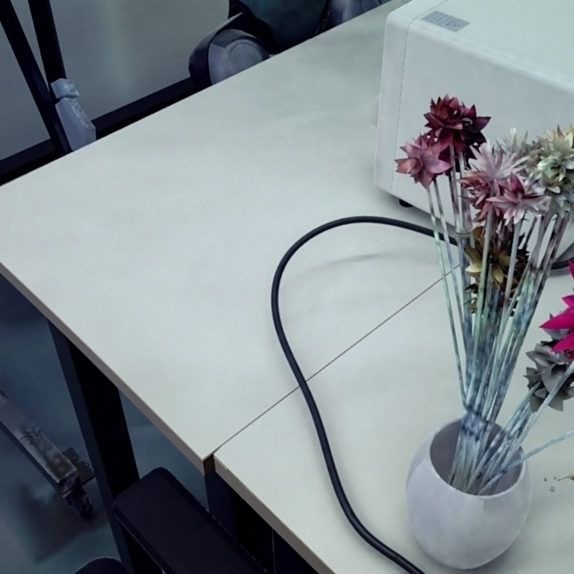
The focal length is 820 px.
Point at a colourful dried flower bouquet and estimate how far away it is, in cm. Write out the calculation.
Pixel: (495, 267)
Endpoints: (483, 116), (483, 494)
Apparent span = 494 - 116 = 378 px
Real span ≈ 21.8 cm
Distance = focal length * real span / apparent span = 820 * 21.8 / 378 = 47.3 cm
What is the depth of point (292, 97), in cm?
91.0
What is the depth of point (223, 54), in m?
1.16
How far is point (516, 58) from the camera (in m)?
0.59
